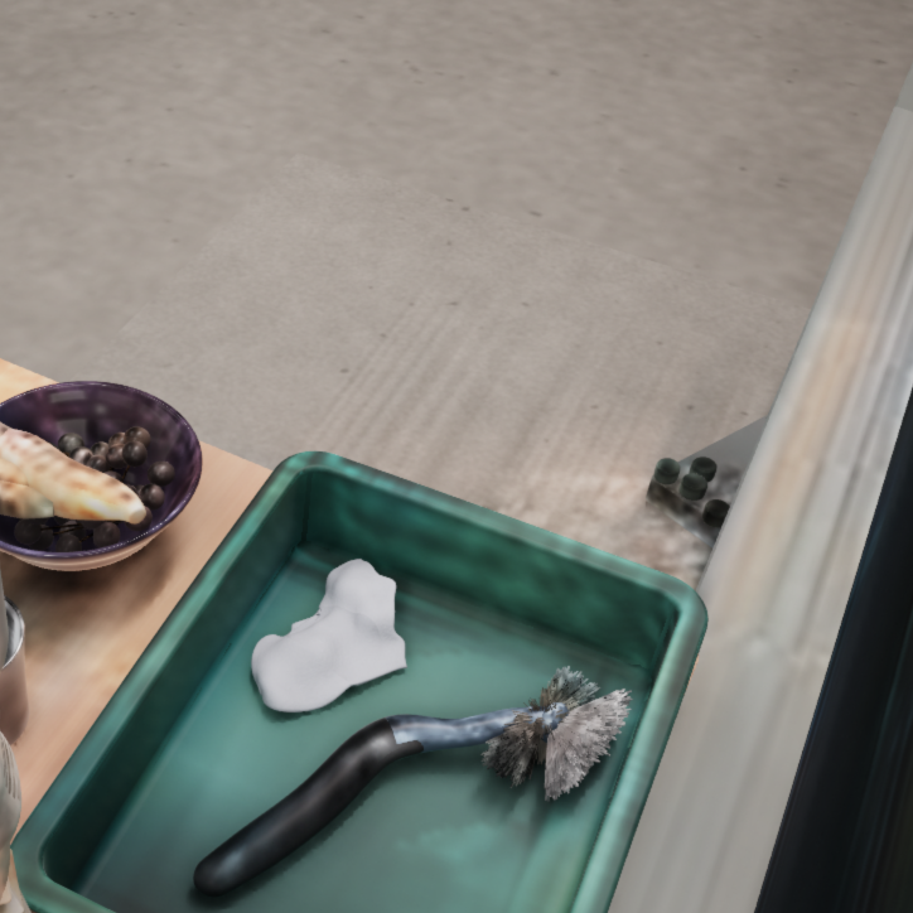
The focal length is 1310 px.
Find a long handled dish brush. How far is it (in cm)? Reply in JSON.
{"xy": [367, 753], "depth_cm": 74.1}
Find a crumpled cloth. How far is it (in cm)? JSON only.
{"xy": [304, 663], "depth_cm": 79.1}
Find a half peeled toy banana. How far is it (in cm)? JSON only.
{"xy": [8, 484], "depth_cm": 80.7}
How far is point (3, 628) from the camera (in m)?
0.432
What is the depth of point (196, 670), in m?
0.776
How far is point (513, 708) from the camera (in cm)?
76.0
